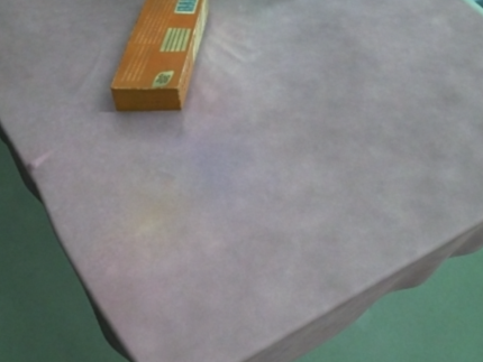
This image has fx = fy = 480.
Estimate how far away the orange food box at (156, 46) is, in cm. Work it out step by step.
Real size ≈ 9.7 cm
Endpoints: (129, 38), (195, 57)
Apparent size = sqrt((195 - 129)^2 + (57 - 38)^2) = 69 px
Distance = focal length * real size / apparent size = 480 * 9.7 / 69 = 67.5 cm
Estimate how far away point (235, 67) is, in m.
0.686
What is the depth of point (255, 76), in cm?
67.7
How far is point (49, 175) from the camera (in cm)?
59.6
